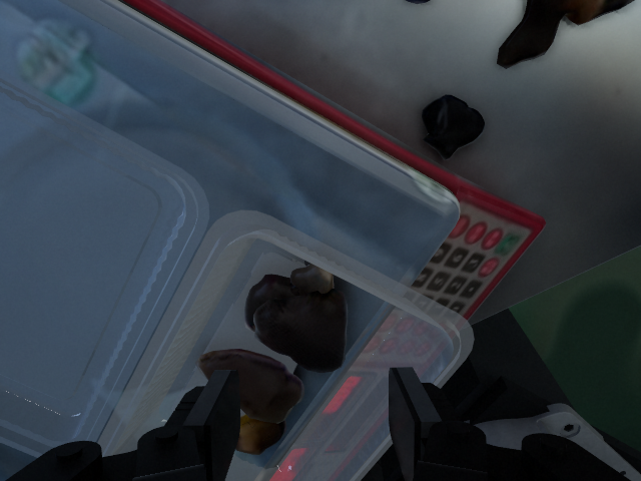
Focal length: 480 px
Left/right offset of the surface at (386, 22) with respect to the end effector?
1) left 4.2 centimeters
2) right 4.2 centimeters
2
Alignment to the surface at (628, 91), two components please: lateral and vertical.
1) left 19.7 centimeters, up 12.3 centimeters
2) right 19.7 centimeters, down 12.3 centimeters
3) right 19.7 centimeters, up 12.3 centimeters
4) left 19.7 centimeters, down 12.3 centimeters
3
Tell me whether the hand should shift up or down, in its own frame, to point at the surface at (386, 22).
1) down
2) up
2
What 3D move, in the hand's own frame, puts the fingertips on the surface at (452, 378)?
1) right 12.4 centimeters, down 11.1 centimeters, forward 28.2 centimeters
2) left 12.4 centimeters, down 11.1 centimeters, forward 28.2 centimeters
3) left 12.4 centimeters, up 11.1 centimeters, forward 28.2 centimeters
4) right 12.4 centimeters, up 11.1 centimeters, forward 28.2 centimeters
1
